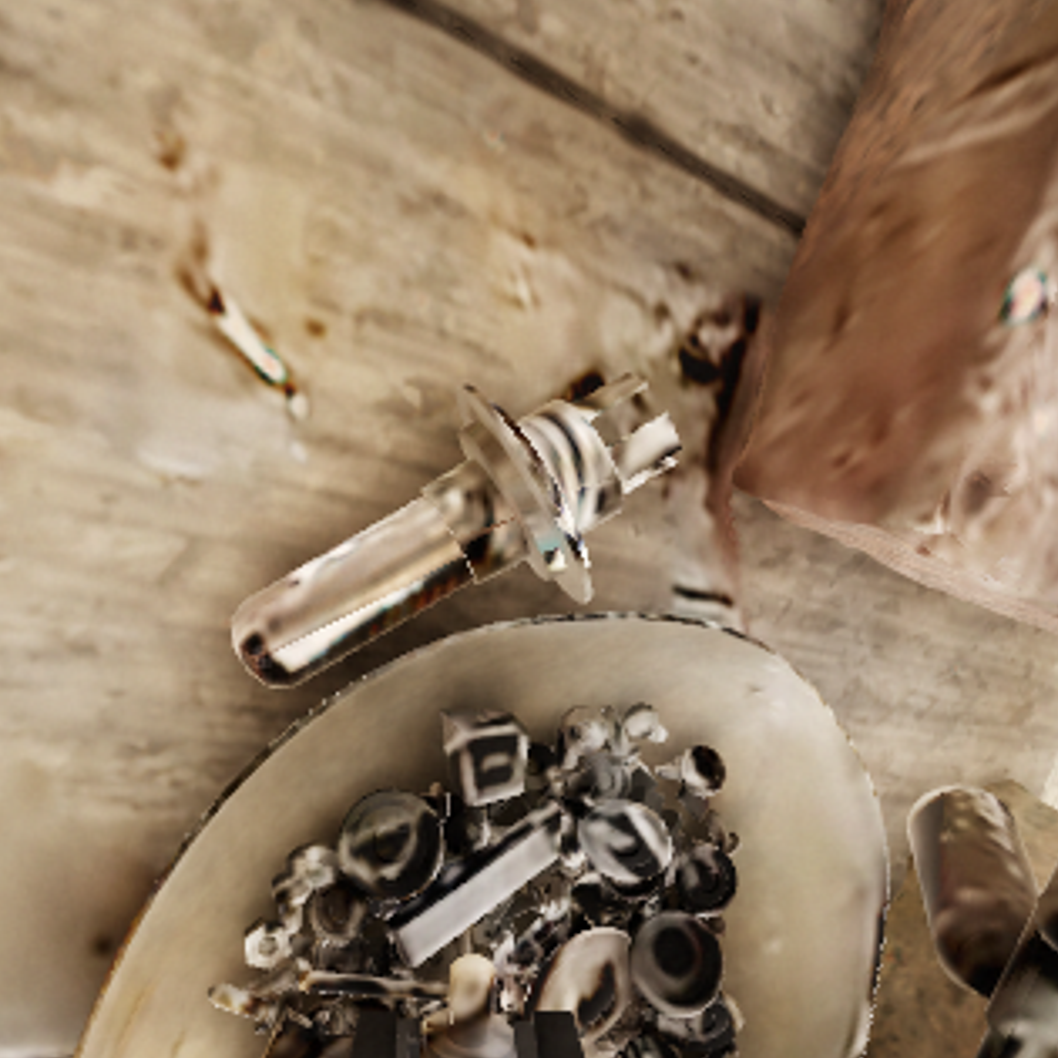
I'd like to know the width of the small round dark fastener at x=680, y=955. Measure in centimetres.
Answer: 2.2 cm
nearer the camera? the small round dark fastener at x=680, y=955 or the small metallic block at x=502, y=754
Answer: The small metallic block
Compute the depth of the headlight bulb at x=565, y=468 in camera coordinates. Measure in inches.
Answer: 5.8 in
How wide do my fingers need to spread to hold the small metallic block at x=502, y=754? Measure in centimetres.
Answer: 1.6 cm
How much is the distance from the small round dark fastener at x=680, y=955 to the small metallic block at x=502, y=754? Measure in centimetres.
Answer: 8.2 cm
